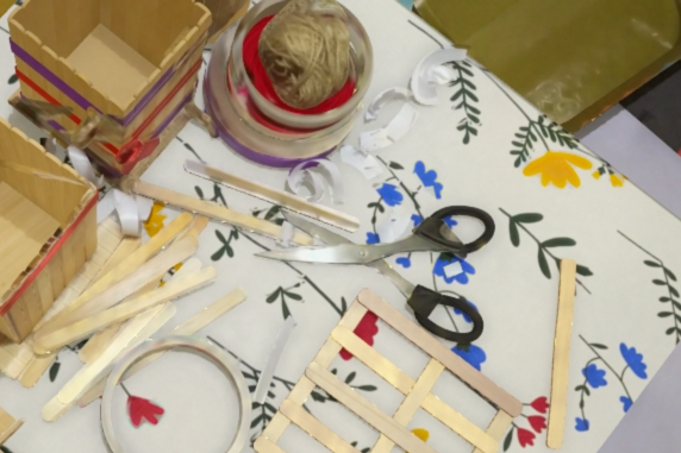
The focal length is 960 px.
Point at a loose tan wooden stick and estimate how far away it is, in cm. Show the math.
Position in the image: (561, 369)
Edges: (553, 449), (568, 259)
Size in the image = √((568 − 553)² + (449 − 259)²) = 191 px
True size ≈ 11.3 cm
Distance = focal length × true size ÷ size in the image = 960 × 11.3 ÷ 191 = 56.8 cm
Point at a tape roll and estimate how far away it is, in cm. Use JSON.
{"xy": [236, 71], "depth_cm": 53.2}
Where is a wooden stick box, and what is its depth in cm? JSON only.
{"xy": [41, 234], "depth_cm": 53.0}
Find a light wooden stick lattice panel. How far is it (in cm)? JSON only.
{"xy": [380, 419], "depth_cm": 53.5}
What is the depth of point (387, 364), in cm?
54.5
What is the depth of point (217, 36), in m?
0.568
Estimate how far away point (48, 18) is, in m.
0.487
